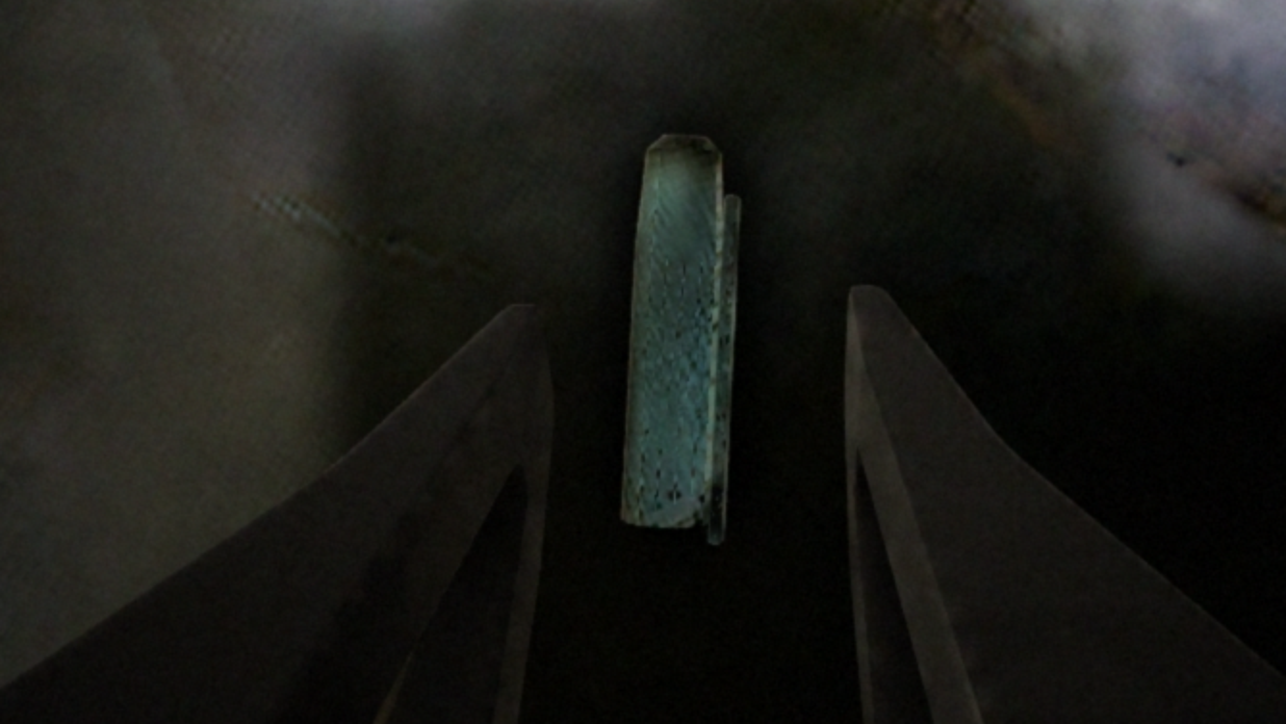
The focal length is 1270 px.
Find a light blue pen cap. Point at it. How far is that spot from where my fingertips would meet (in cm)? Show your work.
Where the fingertips would meet: pixel (695, 347), depth ≈ 12.1 cm
Light blue pen cap: pixel (699, 361), depth ≈ 16.0 cm
Ahead = object depth - fingertip depth = 16.0 - 12.1 = 3.9 cm
Right of the fingertips ≈ -0.2 cm
Down from the fingertips ≈ 0.5 cm
Distance = sqrt(ahead^2 + right^2 + down^2) = sqrt(3.9^2 + (-0.2)^2 + 0.5^2) = 3.9 cm
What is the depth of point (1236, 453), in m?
0.17
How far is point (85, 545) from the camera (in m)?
0.17
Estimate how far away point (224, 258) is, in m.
0.17
